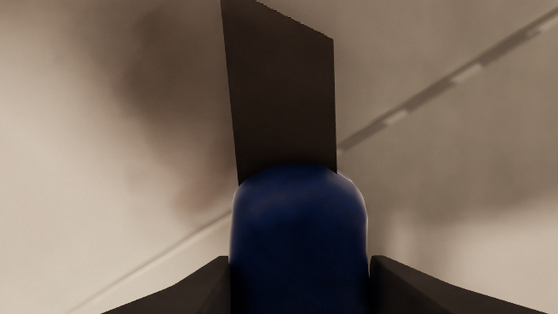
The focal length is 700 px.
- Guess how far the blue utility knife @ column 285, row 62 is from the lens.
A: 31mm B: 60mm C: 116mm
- C
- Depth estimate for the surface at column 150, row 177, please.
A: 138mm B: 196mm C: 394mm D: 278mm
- B
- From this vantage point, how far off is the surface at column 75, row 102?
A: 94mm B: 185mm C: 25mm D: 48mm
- B
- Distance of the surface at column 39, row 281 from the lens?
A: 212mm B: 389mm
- A
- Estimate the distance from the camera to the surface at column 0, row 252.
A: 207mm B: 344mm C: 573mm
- A
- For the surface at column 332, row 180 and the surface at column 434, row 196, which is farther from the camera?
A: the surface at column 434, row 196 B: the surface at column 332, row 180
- A
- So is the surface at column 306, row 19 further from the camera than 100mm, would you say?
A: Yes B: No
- A
